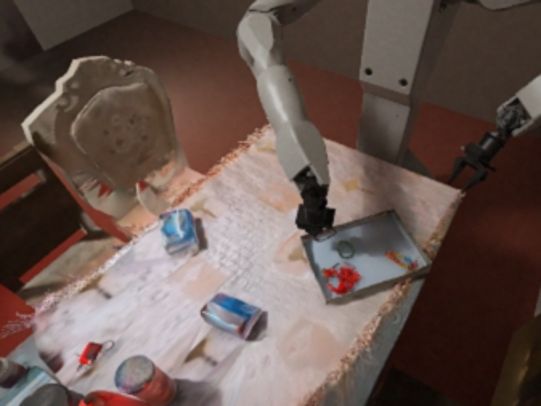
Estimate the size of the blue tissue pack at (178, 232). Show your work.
Real size ~ 14.2 cm
Edge pixels: (174, 210), (182, 253)
Apparent size = sqrt((182 - 174)**2 + (253 - 210)**2) = 44 px
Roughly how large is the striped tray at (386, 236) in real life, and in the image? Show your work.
Real size ~ 33.3 cm
Edge pixels: (311, 271), (414, 238)
Apparent size = sqrt((414 - 311)**2 + (271 - 238)**2) = 108 px
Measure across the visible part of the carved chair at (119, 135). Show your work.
Real size ~ 53.8 cm
Edge pixels: (69, 183), (166, 93)
Apparent size = sqrt((166 - 69)**2 + (183 - 93)**2) = 132 px
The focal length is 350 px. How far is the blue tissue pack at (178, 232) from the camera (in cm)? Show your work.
Distance = focal length * real size / apparent size = 350 * 14.2 / 44 = 113.0 cm
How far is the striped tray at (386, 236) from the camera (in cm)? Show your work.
Distance = focal length * real size / apparent size = 350 * 33.3 / 108 = 107.9 cm
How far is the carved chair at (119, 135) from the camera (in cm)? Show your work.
Distance = focal length * real size / apparent size = 350 * 53.8 / 132 = 142.7 cm
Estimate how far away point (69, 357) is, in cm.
87.2
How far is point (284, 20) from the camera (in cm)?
95.7
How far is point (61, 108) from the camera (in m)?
1.174
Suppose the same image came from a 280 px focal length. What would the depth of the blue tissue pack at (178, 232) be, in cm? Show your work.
Distance = focal length * real size / apparent size = 280 * 14.2 / 44 = 90.4 cm
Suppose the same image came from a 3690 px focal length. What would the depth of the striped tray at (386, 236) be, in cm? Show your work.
Distance = focal length * real size / apparent size = 3690 * 33.3 / 108 = 1137.7 cm
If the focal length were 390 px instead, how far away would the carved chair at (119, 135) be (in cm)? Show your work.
Distance = focal length * real size / apparent size = 390 * 53.8 / 132 = 159.0 cm
